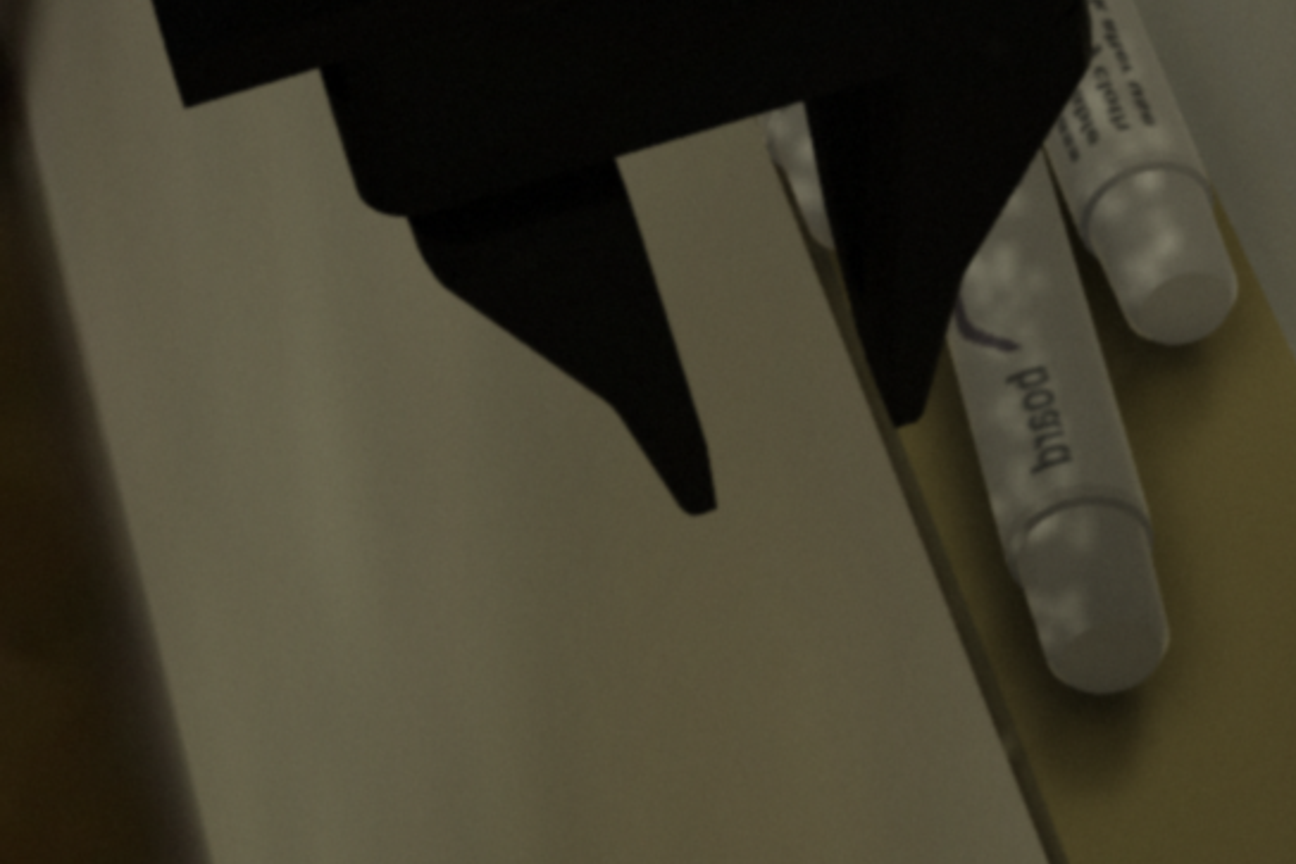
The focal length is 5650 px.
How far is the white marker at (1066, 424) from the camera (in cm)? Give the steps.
True size ≈ 1.8 cm
Edge pixels: (976, 450), (1119, 409)
Size in the image = √((1119 - 976)² + (450 - 409)²) = 149 px
Depth = focal length × true size / size in the image = 5650 × 1.8 / 149 = 68.3 cm
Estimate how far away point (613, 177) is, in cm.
53.3
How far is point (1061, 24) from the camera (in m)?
0.535
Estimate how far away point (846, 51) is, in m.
0.531
